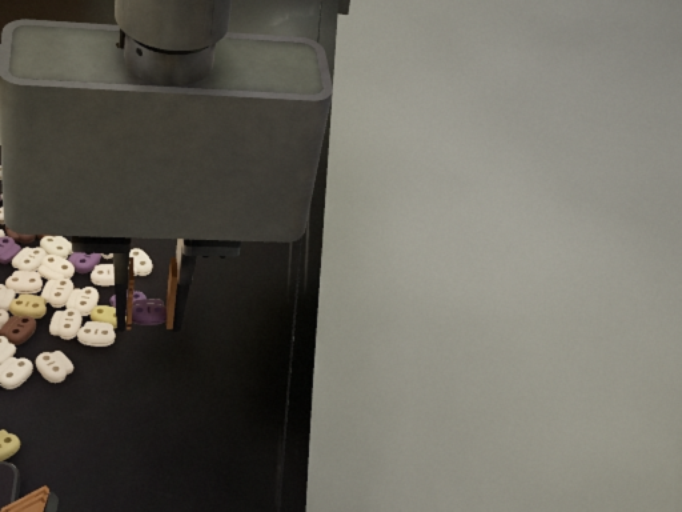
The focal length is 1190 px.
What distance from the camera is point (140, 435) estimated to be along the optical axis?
0.597 metres

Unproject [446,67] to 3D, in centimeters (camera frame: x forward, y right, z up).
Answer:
(233.6, 20.9, 37.1)

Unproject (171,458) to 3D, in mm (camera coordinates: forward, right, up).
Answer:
(589, -84, -100)

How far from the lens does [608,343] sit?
1790 millimetres

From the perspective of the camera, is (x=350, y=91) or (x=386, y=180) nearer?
(x=386, y=180)

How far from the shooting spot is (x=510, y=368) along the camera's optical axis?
1723 millimetres

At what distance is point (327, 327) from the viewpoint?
1.739 m

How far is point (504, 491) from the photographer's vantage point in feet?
5.083

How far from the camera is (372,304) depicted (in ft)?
5.867

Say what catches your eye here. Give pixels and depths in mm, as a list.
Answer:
- brown stopper (17,328): 633 mm
- white stopper (49,266): 673 mm

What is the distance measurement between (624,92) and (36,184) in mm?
1987

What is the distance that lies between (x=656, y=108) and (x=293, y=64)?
1925 millimetres

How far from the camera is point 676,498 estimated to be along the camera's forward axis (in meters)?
1.578

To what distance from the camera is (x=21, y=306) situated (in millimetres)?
646

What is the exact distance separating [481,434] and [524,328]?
23.3 cm

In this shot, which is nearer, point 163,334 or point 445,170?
point 163,334

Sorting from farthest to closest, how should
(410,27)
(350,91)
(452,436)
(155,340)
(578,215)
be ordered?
1. (410,27)
2. (350,91)
3. (578,215)
4. (452,436)
5. (155,340)

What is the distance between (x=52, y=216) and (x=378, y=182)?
59.72 inches
